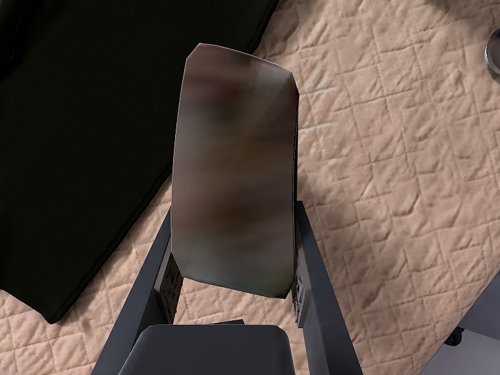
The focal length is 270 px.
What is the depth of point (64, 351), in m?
0.25
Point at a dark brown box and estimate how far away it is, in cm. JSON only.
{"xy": [237, 154], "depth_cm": 10.0}
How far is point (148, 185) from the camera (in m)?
0.24
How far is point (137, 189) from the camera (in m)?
0.24
